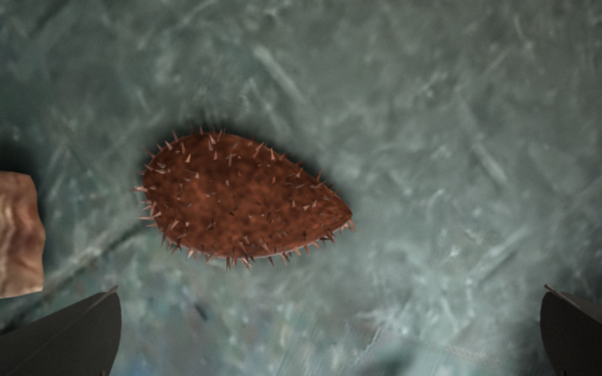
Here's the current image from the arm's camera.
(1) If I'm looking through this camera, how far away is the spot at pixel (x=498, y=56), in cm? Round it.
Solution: Around 14 cm
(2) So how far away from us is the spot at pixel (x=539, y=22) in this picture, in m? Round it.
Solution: Around 0.14 m
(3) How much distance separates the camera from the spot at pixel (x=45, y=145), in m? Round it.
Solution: Around 0.14 m
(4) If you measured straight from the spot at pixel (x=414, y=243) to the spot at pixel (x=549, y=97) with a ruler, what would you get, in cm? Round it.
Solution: Around 4 cm
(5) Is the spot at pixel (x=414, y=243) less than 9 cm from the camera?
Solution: No
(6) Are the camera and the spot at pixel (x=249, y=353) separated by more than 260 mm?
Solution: No
